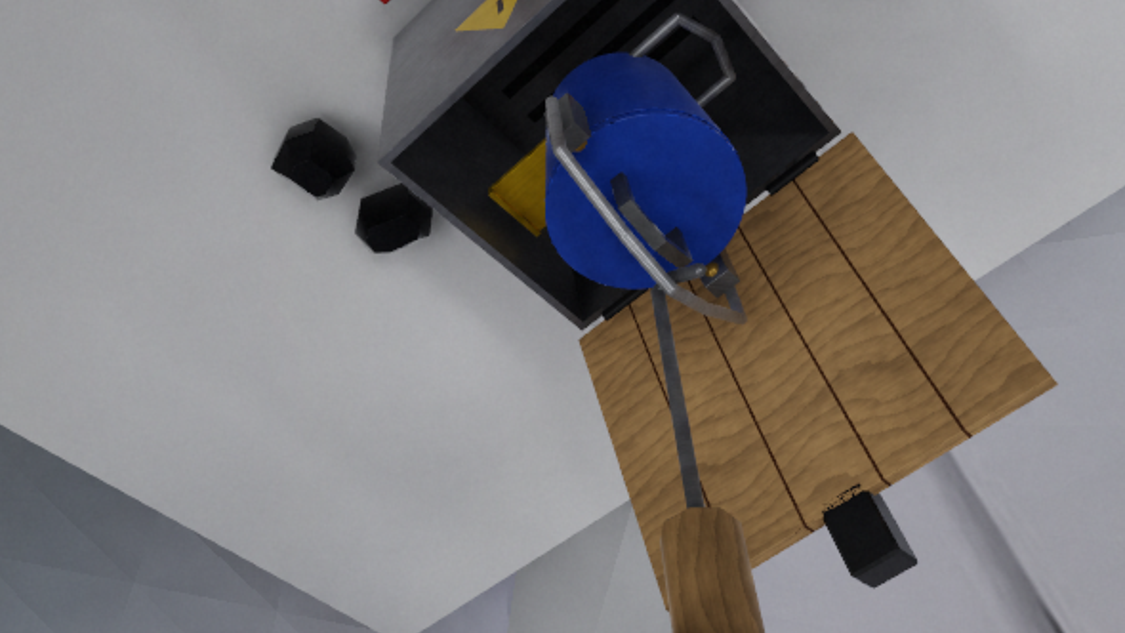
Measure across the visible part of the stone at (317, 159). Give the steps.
Actual size: about 3.6 cm
Endpoints: (284, 137), (348, 180)
Size in the image = sqrt((348 - 284)^2 + (180 - 137)^2) = 77 px
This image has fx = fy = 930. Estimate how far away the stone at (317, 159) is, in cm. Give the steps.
Depth = focal length * actual size / size in the image = 930 * 3.6 / 77 = 43.5 cm
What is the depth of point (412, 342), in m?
0.532
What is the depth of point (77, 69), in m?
0.426
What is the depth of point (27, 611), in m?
0.596
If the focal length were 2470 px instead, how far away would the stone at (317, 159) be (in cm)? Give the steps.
Depth = focal length * actual size / size in the image = 2470 * 3.6 / 77 = 115.5 cm
